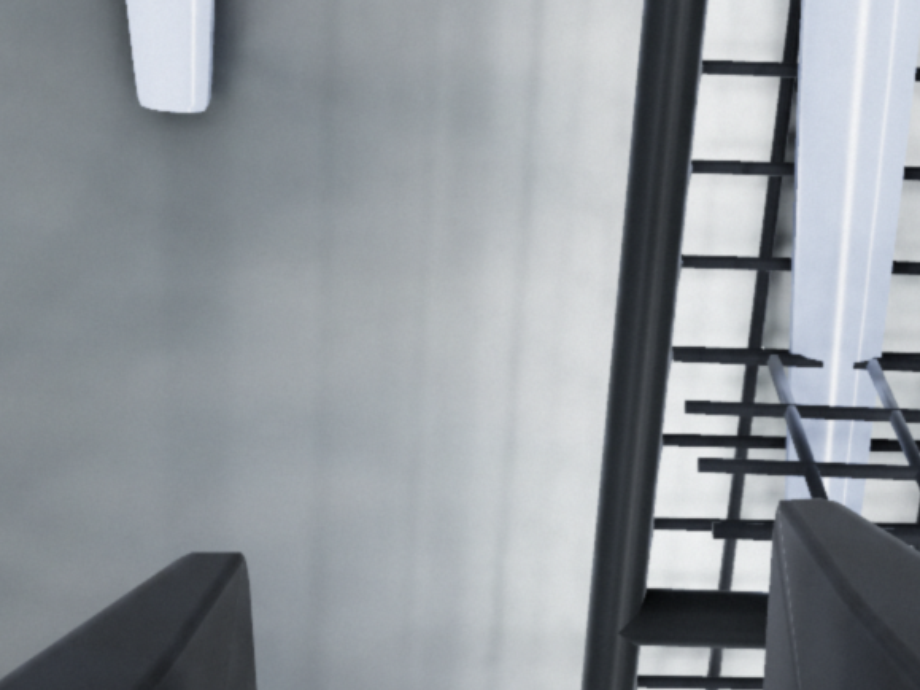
> What is the projected distance from the fingertips to pixel 663,660 along the approach direction, in centimetres? A rough figure will do. Don't use digits.
eight centimetres
> Pixel 752,318 sideways from the fingers: how far, in centimetres? A rough figure will do. Don't use digits.
right by two centimetres
> Left or right of the claw is pixel 663,660?
right
> what's the forward distance to pixel 752,318 from the fingertips along the gripper's pointing direction
In centimetres, please. A rough figure will do. Don't use digits.
eight centimetres
